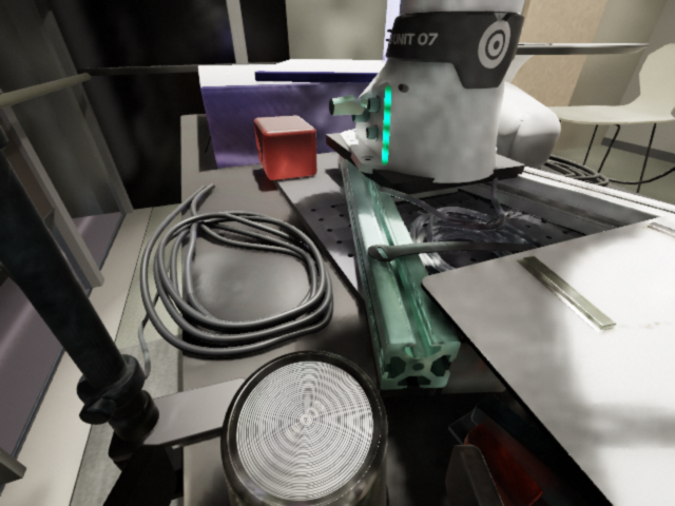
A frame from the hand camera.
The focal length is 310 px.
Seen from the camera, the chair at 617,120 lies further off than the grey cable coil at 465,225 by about 117.6 centimeters.
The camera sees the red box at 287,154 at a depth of 42.7 centimeters.
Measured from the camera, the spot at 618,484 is 10.4 centimeters away.
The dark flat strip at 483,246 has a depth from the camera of 24.3 centimeters.
